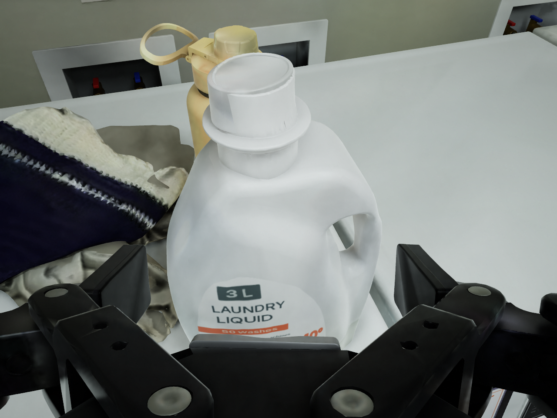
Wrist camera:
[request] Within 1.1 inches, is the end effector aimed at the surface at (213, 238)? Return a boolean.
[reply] False
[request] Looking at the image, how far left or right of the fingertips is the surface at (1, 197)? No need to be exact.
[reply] 11 inches to the left, approximately.
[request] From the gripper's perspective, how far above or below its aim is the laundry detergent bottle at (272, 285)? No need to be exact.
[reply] Nudge it 3 inches down.
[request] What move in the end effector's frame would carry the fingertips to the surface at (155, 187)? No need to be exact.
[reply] It's 6 inches to the left, 2 inches down and 14 inches forward in the gripper's frame.
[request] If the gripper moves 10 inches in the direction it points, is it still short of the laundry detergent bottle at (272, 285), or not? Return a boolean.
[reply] False
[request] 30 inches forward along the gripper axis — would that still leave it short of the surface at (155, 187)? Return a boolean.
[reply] False
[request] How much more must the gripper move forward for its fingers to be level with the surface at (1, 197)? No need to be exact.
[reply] About 11 inches.
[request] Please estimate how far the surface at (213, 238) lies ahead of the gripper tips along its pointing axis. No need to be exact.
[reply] Close to 5 inches.
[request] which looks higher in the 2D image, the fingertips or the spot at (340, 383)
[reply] The fingertips are higher in the 2D image.
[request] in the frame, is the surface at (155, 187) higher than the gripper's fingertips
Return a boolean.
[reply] True.
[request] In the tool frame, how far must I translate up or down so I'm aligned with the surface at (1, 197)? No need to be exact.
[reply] It's 2 inches down in the gripper's frame.
